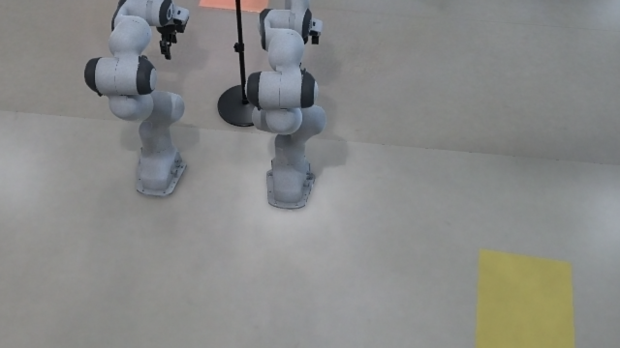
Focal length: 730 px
Between the spot at (92, 62) and the black phone stand at (242, 110), the one that comes first in depth is the spot at (92, 62).
The front-to-back separation from the spot at (315, 297) back to the spot at (480, 50) is 0.7 m.
The distance from the camera to the spot at (481, 245) is 2.6 m.
The direct distance between the black phone stand at (242, 110) and the spot at (480, 50) works out to 1.1 m.
The scene depth at the spot at (300, 194) is 2.7 m.
In this image, the depth of the spot at (201, 158) is roughly 2.9 m.
The distance between the lens and the spot at (574, 226) is 2.7 m.
